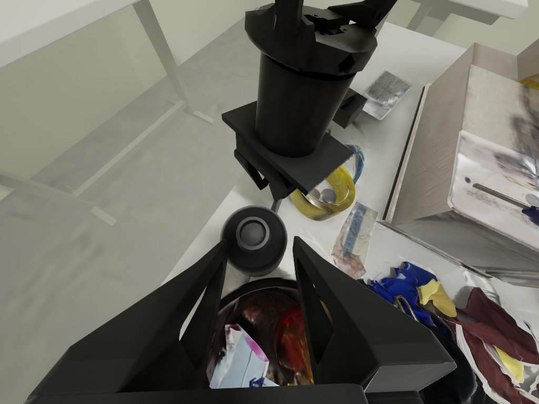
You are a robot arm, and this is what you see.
Q1. For alignment with the yellow fabric scraps at <433, 292>, what lateral step should the arm take?
[A] 23.5 centimeters right
[B] 23.5 centimeters left
A1. A

Q2. Are the gripper and the black thread cone aligned to within 4 centimeters?
[A] No
[B] Yes
A2. B

Q3. What's the along-axis gap between the gripper tips and the yellow fabric scraps at <433, 292>?
[A] 1.8 centimeters
[B] 3.7 centimeters
A3. B

